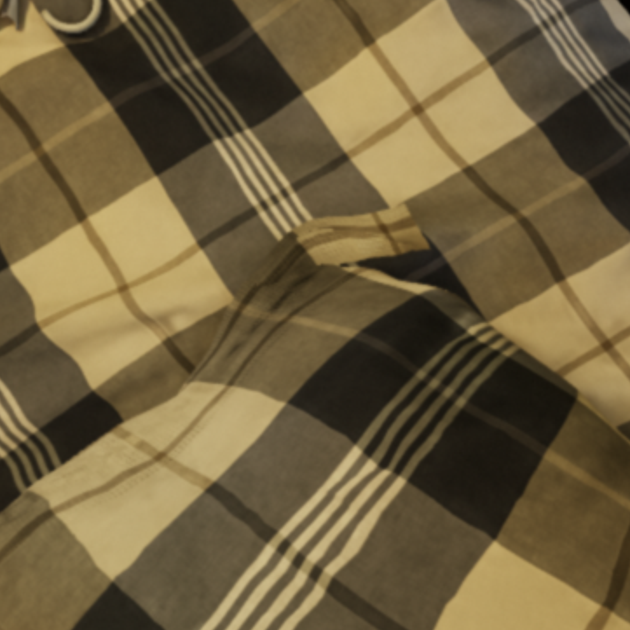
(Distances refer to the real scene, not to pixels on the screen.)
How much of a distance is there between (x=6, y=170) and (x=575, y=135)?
523mm

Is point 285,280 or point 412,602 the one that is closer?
point 412,602

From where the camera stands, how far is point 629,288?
577 mm

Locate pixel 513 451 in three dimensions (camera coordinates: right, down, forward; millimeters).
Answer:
(127, 87, 410)

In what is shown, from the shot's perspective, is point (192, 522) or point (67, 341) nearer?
point (192, 522)

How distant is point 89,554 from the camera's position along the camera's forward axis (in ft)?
1.294

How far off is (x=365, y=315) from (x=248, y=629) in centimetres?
23.5

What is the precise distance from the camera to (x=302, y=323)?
511mm

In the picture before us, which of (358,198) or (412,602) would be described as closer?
(412,602)

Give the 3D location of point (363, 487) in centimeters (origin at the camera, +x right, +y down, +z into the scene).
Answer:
(2.9, 10.3, 38.8)

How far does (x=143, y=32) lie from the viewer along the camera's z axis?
2.148ft

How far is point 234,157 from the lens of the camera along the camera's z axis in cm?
62.7

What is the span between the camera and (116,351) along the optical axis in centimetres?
59.9

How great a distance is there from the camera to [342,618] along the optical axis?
347 mm

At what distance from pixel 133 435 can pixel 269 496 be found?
15.4 cm

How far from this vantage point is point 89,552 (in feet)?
1.297

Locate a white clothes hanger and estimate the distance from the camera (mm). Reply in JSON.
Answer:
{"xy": [84, 27], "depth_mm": 648}

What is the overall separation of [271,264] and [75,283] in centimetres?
19.1
